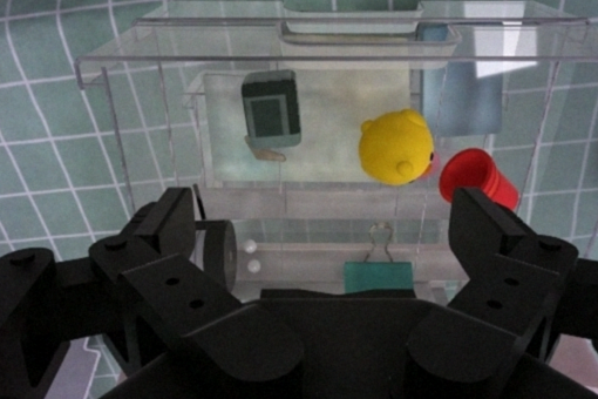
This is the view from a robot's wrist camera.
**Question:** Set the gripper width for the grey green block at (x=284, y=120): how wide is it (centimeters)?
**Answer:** 2.4 centimetres wide.

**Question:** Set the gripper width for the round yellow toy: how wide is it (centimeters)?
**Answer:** 3.3 centimetres wide.

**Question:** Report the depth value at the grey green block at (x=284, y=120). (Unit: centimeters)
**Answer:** Approximately 19.9 centimetres.

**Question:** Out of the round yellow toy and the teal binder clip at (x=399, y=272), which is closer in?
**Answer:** The round yellow toy is nearer.

